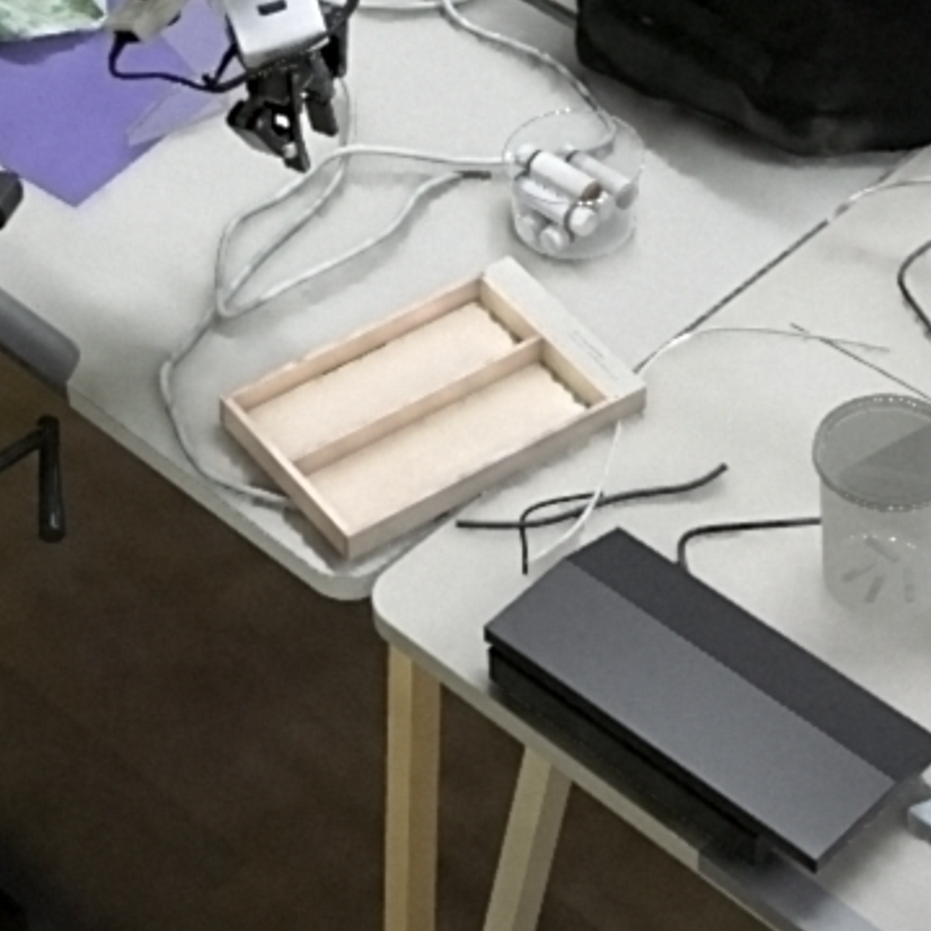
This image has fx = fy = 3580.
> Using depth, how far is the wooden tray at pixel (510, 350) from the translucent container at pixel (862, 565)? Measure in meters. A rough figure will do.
I'd say 0.4 m.
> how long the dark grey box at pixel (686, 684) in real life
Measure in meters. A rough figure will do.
close to 0.3 m
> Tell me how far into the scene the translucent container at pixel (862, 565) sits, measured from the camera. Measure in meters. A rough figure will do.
It's roughly 2.6 m from the lens.
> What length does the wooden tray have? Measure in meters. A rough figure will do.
About 0.3 m, I think.
